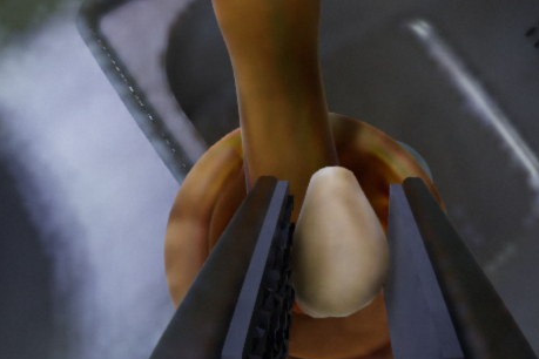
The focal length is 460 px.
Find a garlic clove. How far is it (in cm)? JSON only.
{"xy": [323, 245], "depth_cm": 7.7}
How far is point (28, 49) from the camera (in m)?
0.21
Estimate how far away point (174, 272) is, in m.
0.12
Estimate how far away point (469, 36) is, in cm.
46.5
